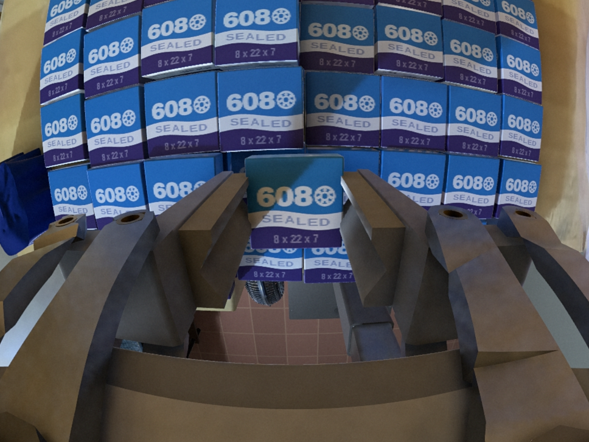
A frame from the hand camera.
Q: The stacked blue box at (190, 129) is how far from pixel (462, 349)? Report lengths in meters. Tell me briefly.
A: Estimated: 0.122 metres.
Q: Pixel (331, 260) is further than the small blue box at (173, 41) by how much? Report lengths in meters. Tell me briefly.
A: I'd say 0.047 metres.
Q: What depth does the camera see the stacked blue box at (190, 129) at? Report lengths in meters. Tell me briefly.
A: 0.114 metres or so.
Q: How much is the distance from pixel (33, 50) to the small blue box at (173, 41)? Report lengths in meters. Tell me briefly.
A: About 0.147 metres.
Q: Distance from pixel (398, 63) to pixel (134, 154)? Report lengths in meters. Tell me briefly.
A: Roughly 0.132 metres in a straight line.
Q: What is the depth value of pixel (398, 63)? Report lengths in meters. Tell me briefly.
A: 0.117 metres, roughly.
